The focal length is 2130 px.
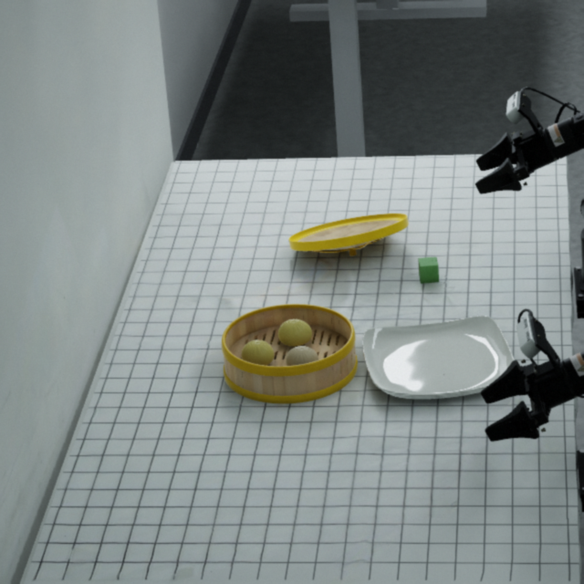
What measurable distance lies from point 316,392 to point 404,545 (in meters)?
0.439

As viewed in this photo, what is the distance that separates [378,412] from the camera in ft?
11.032

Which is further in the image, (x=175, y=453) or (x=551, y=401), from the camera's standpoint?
(x=175, y=453)

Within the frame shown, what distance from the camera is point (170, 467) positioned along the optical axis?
10.704 ft

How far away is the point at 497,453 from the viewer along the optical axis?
3.235 m

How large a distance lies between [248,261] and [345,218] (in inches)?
9.27

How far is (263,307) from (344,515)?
1.812ft

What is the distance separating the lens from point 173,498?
3.185 meters

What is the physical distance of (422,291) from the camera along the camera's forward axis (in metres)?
3.715

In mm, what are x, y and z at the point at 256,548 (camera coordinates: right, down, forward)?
(-50, 369, 3054)

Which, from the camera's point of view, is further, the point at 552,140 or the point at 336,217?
the point at 336,217

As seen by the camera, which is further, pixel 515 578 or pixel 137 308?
pixel 137 308

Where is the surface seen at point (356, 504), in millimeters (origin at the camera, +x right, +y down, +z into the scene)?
(95, 313, 3138)

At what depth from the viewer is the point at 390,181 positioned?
13.537 feet

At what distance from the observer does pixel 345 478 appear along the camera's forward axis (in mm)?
3202

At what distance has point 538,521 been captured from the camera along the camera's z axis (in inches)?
120.71

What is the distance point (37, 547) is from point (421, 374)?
2.362 feet
